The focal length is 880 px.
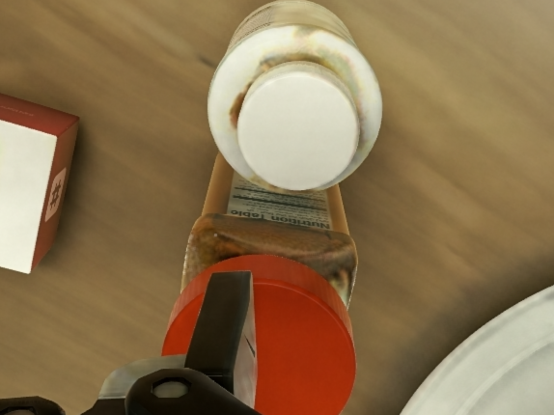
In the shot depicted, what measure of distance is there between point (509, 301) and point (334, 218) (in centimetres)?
10.3

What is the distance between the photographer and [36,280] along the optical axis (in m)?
0.307

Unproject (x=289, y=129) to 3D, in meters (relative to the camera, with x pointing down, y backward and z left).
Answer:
(-0.017, -0.191, -0.003)

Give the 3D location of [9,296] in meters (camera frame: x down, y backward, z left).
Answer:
(0.031, -0.309, 0.093)

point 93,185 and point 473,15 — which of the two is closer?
point 473,15

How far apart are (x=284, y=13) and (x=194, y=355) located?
0.133m

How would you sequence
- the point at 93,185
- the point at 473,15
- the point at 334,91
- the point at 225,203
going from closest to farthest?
the point at 334,91
the point at 225,203
the point at 473,15
the point at 93,185

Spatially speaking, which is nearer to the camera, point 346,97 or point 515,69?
point 346,97

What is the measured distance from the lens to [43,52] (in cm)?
28.2

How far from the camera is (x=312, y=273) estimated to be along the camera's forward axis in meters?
0.201

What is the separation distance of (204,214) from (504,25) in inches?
4.75

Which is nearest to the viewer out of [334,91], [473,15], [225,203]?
[334,91]

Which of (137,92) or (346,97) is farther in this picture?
(137,92)

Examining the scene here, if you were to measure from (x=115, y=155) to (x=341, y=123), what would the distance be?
12.2 centimetres

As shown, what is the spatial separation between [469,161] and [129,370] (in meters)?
0.188

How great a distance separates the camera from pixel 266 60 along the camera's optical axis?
0.670 ft

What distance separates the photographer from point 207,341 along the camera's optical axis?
0.423ft

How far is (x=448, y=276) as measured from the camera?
0.304 meters

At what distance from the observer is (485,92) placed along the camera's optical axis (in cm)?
28.3

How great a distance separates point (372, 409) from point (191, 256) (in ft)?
0.450

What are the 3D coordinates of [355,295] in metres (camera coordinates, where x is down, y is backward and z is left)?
(0.031, -0.307, -0.028)

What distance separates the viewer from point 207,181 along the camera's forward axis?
11.60 inches

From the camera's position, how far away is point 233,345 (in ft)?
0.421
